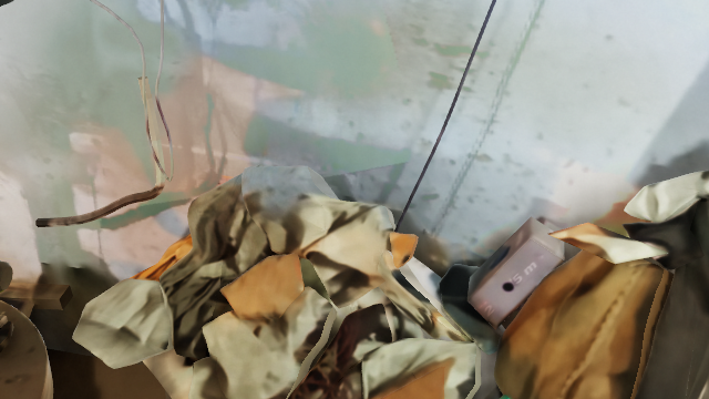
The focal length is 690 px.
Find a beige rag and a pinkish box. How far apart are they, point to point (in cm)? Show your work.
Beige rag: pixel (298, 198), depth ≈ 110.6 cm
Pinkish box: pixel (531, 257), depth ≈ 115.1 cm
Gap across the image ≈ 39.8 cm
Depth gap = 115.1 - 110.6 = 4.5 cm
Total distance = √(gap across the image² + depth gap²) = √(39.8² + 4.5²) = 40.1 cm
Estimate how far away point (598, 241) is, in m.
1.022
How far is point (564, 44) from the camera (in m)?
1.090
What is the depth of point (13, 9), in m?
1.180
